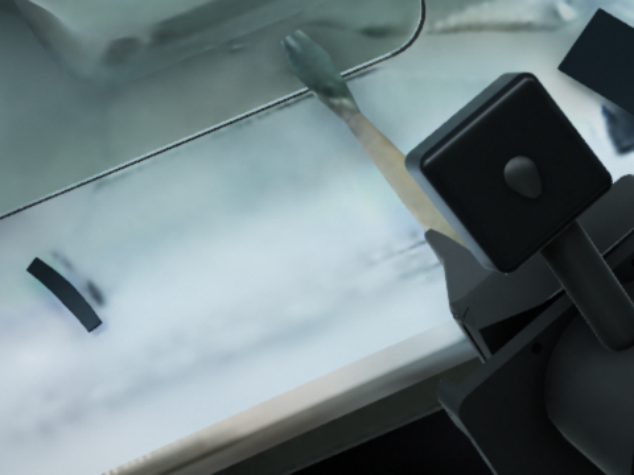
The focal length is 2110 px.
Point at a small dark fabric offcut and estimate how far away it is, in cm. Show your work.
Location: (78, 302)
Edge pixels: (32, 261), (98, 325)
Size in the image = √((98 − 32)² + (325 − 261)²) = 92 px
Physical size ≈ 3.4 cm
Depth = focal length × physical size ÷ size in the image = 2110 × 3.4 ÷ 92 = 78.0 cm
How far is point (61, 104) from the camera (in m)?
0.764
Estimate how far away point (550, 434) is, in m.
0.641
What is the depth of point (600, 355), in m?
0.612
